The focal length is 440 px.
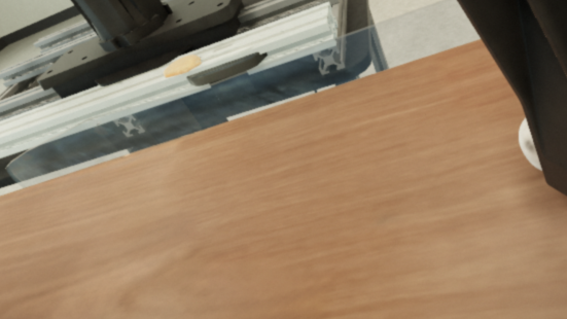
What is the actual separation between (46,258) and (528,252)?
0.740 feet

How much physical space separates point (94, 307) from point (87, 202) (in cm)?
8.8

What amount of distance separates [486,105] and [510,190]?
0.167 ft

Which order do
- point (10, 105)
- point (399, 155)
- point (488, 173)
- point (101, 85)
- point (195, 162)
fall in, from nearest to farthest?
point (488, 173) → point (399, 155) → point (195, 162) → point (101, 85) → point (10, 105)

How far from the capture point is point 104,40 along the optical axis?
40.2 cm

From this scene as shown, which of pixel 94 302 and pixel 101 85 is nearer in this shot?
pixel 94 302

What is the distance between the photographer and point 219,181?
0.728ft

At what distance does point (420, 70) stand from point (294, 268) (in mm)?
124

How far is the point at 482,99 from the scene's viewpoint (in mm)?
181

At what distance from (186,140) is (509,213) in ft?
0.629

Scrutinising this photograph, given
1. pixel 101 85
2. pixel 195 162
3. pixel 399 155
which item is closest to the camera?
pixel 399 155

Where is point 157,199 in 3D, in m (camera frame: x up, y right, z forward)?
(-0.021, -0.063, 0.235)

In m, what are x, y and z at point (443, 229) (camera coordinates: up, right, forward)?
(-0.024, 0.054, 0.140)

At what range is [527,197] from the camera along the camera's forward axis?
0.442ft

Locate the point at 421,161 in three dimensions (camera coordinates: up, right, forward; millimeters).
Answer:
(-1, 56, 169)

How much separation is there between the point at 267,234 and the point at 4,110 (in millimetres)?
440

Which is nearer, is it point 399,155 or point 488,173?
point 488,173

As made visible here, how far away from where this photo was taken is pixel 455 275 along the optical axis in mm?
126

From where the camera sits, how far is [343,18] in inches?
15.04

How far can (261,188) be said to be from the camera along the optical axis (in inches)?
7.96

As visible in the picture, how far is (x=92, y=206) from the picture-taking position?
10.22 inches

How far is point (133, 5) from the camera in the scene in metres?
0.385
